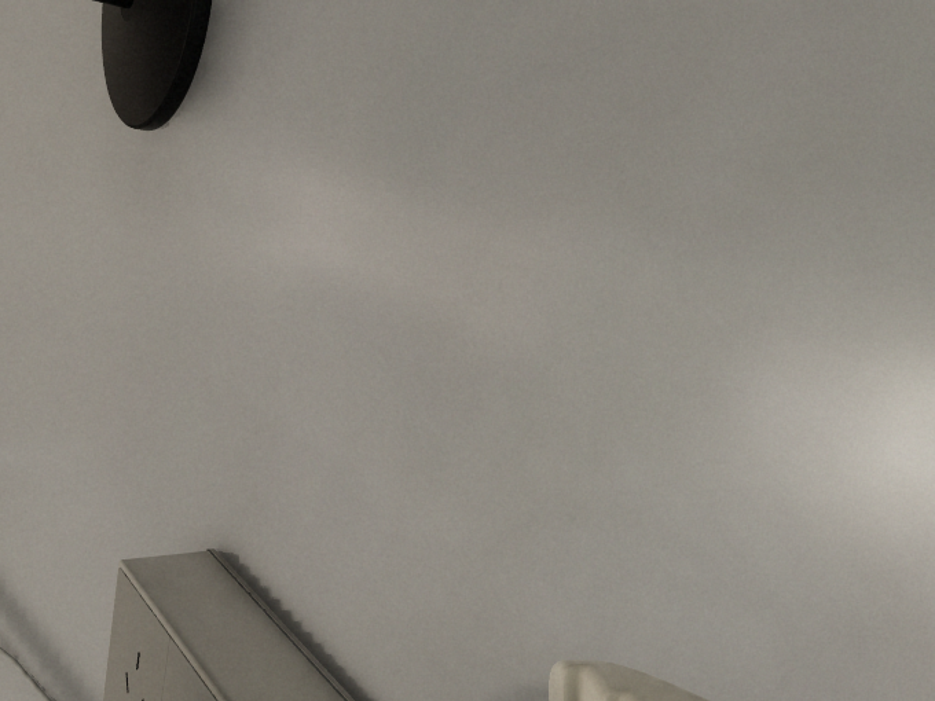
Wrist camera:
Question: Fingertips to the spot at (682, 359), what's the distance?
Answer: Approx. 109 millimeters.

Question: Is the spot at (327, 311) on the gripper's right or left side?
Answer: Left.

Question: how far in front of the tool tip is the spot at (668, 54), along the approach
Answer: Approx. 95 millimeters.

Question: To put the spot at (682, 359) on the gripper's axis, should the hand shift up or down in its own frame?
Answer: Up.

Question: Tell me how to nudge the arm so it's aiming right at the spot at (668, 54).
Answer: Right by 54 millimeters, up by 93 millimeters.

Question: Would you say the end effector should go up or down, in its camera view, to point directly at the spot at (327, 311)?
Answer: Up.

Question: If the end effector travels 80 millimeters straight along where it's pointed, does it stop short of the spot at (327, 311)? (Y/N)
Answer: Y.

